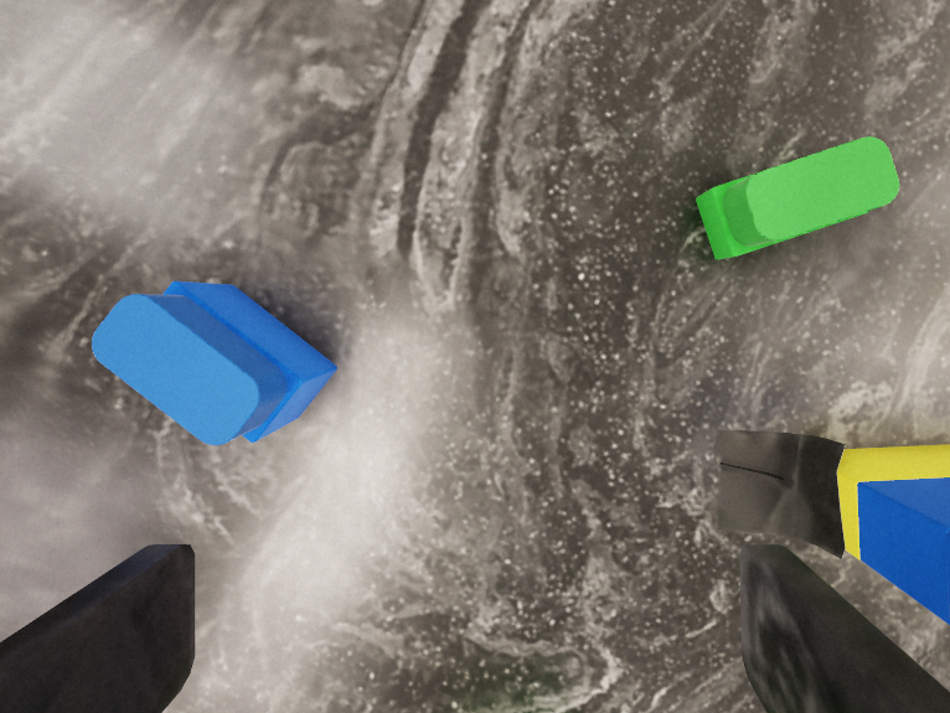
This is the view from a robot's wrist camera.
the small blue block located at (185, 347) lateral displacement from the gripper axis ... 4.1 inches to the left
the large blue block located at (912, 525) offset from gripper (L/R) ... 5.6 inches to the right
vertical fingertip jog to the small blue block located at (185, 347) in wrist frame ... 1.4 inches up
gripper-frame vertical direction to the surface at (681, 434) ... down
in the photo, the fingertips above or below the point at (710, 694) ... above
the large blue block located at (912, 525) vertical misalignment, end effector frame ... 1.0 inches down
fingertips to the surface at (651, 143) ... 7.7 inches
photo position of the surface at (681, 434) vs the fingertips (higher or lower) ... higher
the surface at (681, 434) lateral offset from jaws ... 3.4 inches to the right
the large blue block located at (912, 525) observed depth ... 6.3 inches
